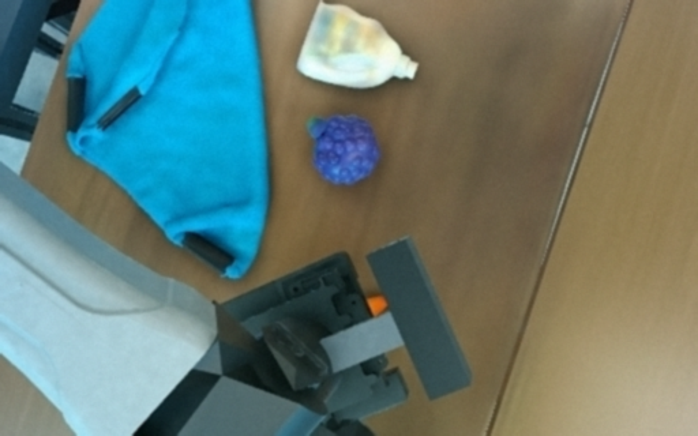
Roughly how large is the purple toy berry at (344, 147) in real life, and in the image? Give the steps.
True size ≈ 5.6 cm
Edges: (339, 116), (351, 183)
Size in the image = √((351 - 339)² + (183 - 116)²) = 68 px
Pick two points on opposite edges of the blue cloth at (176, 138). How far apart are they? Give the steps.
True size ≈ 16.7 cm
Edges: (68, 138), (266, 138)
Size in the image = 266 - 68 = 198 px
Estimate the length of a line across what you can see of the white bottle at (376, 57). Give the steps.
True size ≈ 9.4 cm
Edges: (307, 34), (415, 70)
Size in the image = √((415 - 307)² + (70 - 34)²) = 114 px
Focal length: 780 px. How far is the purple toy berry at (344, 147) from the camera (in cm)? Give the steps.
Distance = focal length × true size / size in the image = 780 × 5.6 / 68 = 64.2 cm
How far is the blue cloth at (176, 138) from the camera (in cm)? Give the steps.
Distance = focal length × true size / size in the image = 780 × 16.7 / 198 = 65.8 cm
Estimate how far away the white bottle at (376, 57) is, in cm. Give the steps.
Distance = focal length × true size / size in the image = 780 × 9.4 / 114 = 64.3 cm
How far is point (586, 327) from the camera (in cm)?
54.0
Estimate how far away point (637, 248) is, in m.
0.54
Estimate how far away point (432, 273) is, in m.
0.66
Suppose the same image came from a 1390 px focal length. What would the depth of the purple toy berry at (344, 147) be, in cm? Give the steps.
Distance = focal length × true size / size in the image = 1390 × 5.6 / 68 = 114.5 cm
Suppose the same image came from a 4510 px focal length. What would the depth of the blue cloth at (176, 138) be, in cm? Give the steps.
Distance = focal length × true size / size in the image = 4510 × 16.7 / 198 = 380.4 cm
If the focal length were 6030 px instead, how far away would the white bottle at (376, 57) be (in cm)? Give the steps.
Distance = focal length × true size / size in the image = 6030 × 9.4 / 114 = 497.2 cm
